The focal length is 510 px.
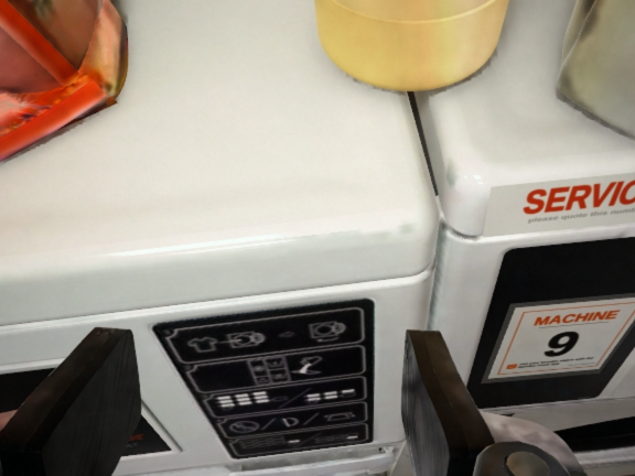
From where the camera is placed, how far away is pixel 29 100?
0.817ft

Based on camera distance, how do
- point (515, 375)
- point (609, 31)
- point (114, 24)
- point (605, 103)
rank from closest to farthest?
point (609, 31)
point (605, 103)
point (114, 24)
point (515, 375)

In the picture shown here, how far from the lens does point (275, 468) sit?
16.27 inches

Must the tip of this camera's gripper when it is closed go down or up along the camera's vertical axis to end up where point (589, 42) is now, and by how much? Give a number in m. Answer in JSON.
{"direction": "up", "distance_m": 0.104}

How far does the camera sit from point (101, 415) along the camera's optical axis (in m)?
0.090

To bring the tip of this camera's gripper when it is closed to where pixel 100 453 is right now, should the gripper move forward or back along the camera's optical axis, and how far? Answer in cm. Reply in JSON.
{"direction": "back", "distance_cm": 2.2}

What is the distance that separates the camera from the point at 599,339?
327mm

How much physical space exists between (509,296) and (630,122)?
11.1 cm

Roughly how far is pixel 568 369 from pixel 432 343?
30.9cm

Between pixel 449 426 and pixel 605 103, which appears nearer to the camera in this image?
pixel 449 426

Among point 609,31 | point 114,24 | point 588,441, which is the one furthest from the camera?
point 588,441

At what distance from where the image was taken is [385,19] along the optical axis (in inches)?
8.39

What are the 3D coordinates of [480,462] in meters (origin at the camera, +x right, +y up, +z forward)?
(0.020, -0.028, 0.063)

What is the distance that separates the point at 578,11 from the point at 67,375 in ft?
0.789

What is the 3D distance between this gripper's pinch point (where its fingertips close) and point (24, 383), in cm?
23.0

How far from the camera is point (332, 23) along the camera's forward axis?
23.5cm

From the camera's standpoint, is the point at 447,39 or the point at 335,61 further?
the point at 335,61

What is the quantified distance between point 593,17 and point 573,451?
0.872 m

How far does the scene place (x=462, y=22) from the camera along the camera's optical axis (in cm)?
21.3

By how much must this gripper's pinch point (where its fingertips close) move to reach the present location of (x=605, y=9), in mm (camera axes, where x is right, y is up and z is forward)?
(113, 109, 72)

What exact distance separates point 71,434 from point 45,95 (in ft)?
0.724

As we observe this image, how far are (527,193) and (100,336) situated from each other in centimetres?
18.8

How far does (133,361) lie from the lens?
0.348 ft

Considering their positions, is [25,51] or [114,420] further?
[25,51]

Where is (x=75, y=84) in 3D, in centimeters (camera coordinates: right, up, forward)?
(-11.8, 7.5, 25.4)

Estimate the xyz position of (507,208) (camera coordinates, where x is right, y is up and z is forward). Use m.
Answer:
(0.087, 0.013, 0.232)

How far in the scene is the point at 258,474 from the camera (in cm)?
41.5
